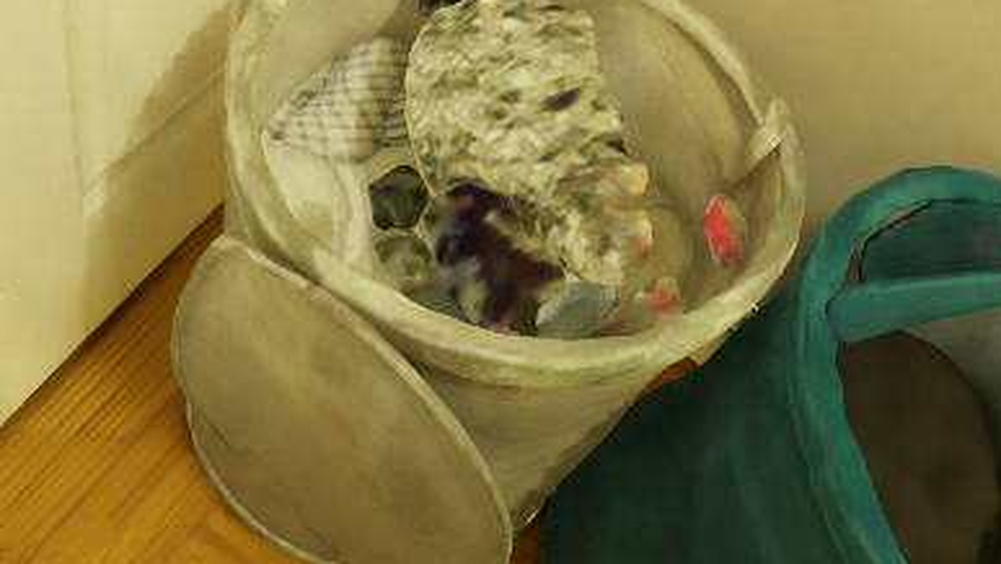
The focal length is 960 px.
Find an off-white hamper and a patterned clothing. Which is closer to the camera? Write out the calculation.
Off-white hamper: at (446, 443), depth ≈ 57.2 cm
Patterned clothing: at (472, 60), depth ≈ 76.4 cm
Depths: 57.2 < 76.4
Answer: off-white hamper
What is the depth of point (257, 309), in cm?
63.9
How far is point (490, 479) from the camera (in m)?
0.566
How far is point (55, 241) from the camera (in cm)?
81.9
